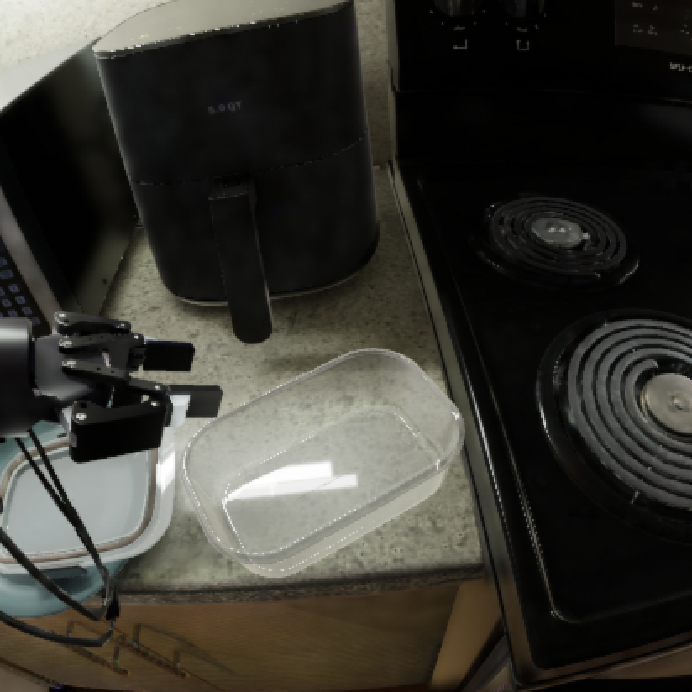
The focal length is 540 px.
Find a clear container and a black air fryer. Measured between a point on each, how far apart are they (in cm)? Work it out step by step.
Clear container: pixel (378, 419), depth ≈ 46.3 cm
Black air fryer: pixel (251, 73), depth ≈ 37.9 cm
Offset across the image ≈ 30.2 cm
Depth offset = 46.3 − 37.9 = 8.4 cm
Distance = √(offset across the image² + depth offset²) = √(30.2² + 8.4²) = 31.3 cm
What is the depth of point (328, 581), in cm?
37.4
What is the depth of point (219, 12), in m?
0.40
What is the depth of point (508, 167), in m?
0.62
